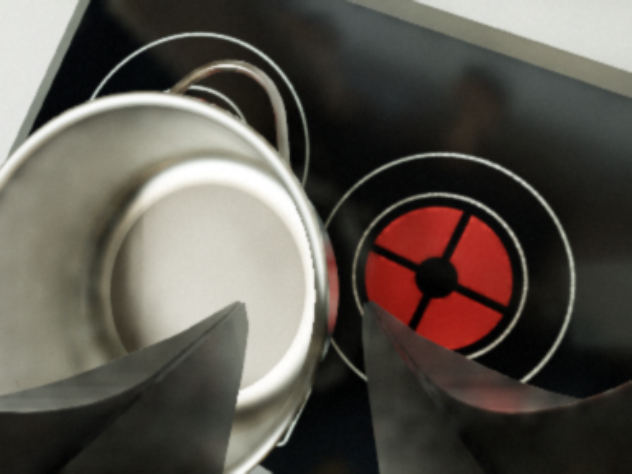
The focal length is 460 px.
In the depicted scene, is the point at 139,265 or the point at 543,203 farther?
the point at 139,265

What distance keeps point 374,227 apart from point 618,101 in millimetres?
94

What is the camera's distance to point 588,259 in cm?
15.5

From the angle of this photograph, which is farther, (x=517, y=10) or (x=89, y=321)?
(x=89, y=321)

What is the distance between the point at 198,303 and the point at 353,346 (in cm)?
6.3

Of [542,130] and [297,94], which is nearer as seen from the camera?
[542,130]

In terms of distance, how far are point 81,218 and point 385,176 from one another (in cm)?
12.2

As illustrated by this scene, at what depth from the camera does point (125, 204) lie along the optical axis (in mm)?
193

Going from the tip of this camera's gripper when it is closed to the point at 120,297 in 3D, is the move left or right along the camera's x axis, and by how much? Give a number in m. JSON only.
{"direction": "left", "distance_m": 0.078}

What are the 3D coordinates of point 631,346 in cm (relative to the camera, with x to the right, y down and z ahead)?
(10.4, 3.6, 15.0)

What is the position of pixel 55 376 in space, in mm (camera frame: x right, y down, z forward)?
(-95, 51, 169)

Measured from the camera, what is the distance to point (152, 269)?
189mm

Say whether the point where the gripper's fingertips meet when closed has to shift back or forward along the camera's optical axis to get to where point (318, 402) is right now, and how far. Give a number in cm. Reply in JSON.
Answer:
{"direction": "forward", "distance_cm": 4.1}

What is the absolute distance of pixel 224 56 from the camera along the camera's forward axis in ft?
0.629

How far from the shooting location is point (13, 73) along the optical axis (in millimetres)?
220

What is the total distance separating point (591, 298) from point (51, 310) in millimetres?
197

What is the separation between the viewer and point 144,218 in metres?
0.192

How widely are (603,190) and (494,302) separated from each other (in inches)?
2.07

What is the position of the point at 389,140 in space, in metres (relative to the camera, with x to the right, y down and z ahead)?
(0.028, -0.036, 0.174)

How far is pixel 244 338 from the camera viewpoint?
0.126m

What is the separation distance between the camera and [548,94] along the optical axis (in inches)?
6.39

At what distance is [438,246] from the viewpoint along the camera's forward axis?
166 mm

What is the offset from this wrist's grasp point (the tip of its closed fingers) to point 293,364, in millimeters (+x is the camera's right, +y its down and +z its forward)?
(-5, 27, 43)

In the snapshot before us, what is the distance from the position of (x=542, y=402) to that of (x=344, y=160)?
0.446ft

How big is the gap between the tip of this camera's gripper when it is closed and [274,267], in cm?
5.1
